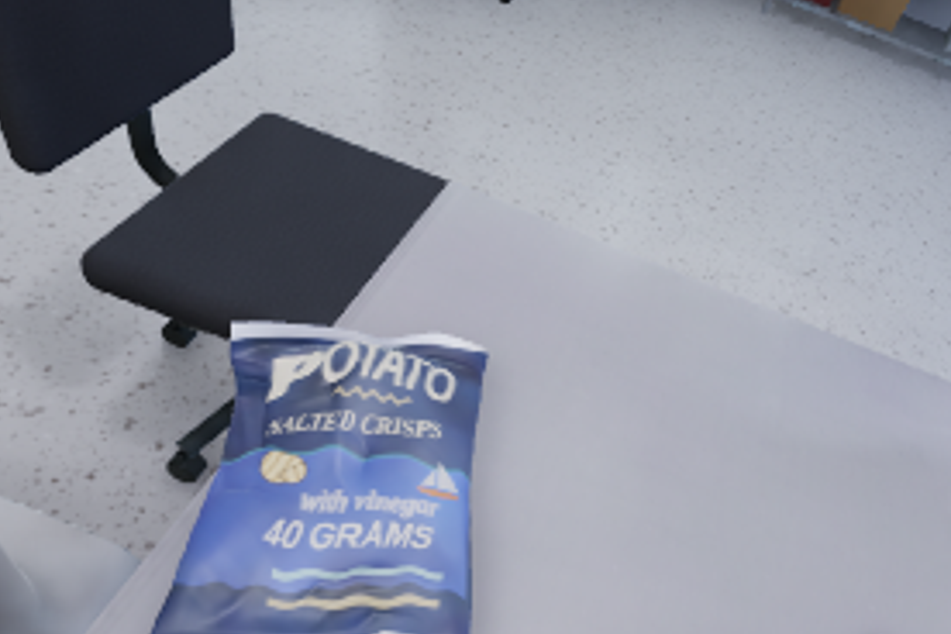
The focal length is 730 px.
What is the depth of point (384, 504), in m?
0.359
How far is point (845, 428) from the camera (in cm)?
54.9
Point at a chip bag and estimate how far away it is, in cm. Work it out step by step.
Location: (391, 470)
Edge pixels: (210, 488), (471, 503)
Size in the image = √((471 − 210)² + (503 − 488)²) = 261 px
Physical size ≈ 12.7 cm
Distance from the camera = focal length × physical size / size in the image = 730 × 12.7 / 261 = 35.5 cm
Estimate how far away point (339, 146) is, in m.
1.226
